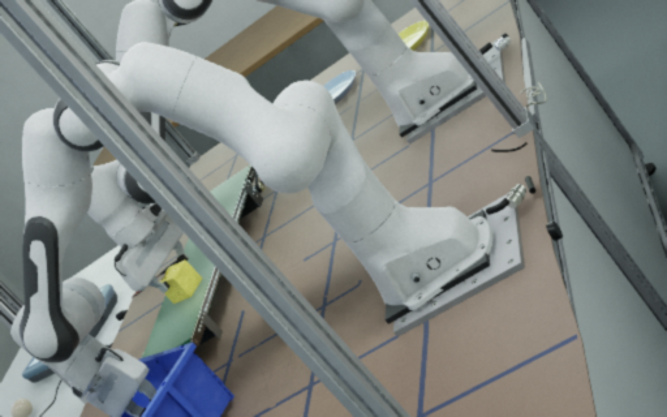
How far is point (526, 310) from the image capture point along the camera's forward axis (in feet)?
5.429

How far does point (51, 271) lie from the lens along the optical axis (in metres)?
1.838

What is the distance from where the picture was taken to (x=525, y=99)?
7.402 ft

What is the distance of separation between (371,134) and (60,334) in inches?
42.02

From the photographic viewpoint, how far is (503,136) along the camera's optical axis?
219.0 cm

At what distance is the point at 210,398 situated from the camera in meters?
2.024

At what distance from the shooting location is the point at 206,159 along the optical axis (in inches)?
139.03

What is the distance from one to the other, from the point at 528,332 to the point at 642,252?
108.3cm

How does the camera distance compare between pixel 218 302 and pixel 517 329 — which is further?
pixel 218 302

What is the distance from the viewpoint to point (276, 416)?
6.269 feet

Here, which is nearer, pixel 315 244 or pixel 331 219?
pixel 331 219

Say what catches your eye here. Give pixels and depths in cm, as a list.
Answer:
- yellow block (184,288): 241.9 cm

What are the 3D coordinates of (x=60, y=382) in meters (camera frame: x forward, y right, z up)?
(3.021, -0.737, -0.470)

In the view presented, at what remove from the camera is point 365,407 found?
102.1 centimetres

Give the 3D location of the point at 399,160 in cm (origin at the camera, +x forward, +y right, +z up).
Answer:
(244.9, 14.4, 10.4)

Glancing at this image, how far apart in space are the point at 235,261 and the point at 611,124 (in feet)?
8.461

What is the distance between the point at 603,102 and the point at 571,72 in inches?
8.12

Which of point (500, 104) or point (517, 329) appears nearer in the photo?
point (517, 329)
